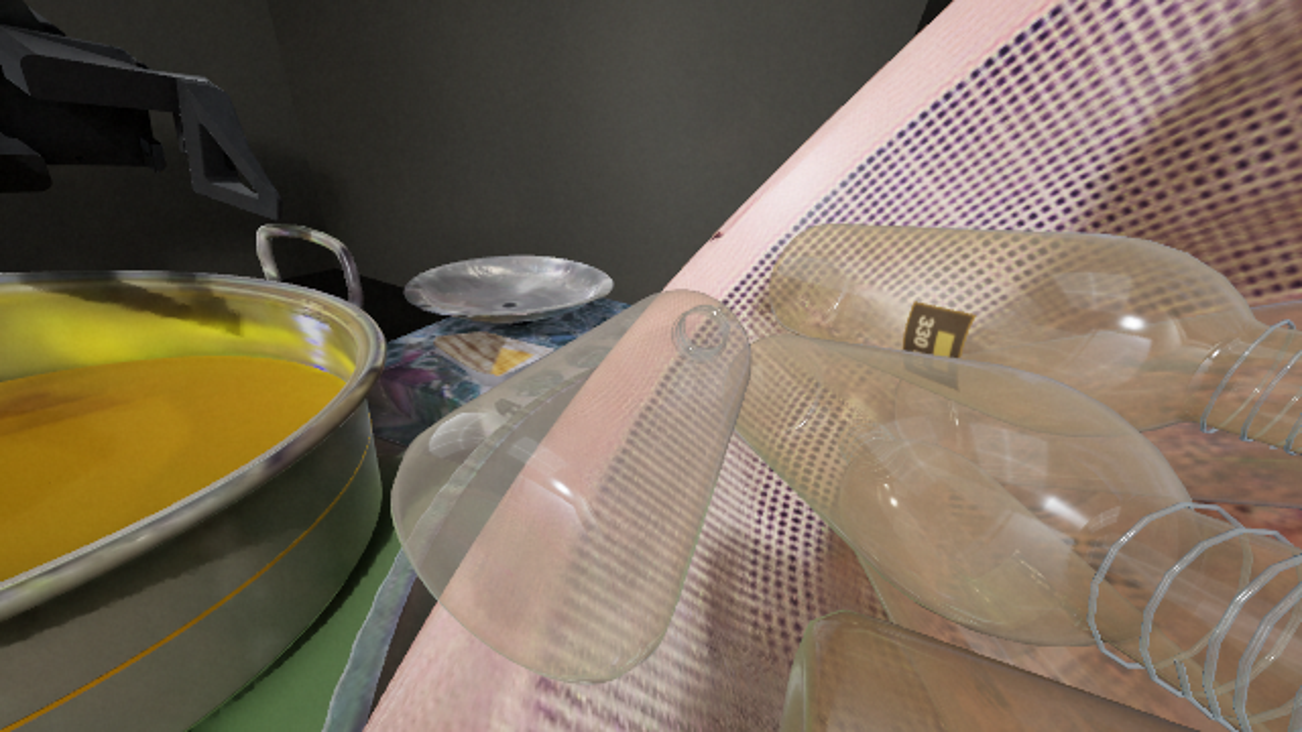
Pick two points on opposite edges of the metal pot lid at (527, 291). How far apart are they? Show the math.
Actual span ≈ 24.9 cm
Opposite edges: (405, 291), (609, 291)
Span in pixels = 609 - 405 = 204 px
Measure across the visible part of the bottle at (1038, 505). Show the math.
Actual span ≈ 5.1 cm
Opposite edges: (988, 634), (1082, 392)
Span in pixels = sqrt((1082 - 988)^2 + (634 - 392)^2) = 260 px
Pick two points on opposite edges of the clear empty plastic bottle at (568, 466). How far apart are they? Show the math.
Actual span ≈ 5.5 cm
Opposite edges: (435, 424), (707, 511)
Span in pixels = sqrt((707 - 435)^2 + (511 - 424)^2) = 286 px
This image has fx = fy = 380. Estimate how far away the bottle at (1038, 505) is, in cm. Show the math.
Distance = focal length * actual span / span in pixels = 380 * 5.1 / 260 = 7.5 cm
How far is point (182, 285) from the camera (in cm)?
25.1
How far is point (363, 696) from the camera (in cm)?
7.8
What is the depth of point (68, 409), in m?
0.214
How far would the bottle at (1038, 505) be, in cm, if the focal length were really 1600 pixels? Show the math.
Distance = focal length * actual span / span in pixels = 1600 * 5.1 / 260 = 31.4 cm
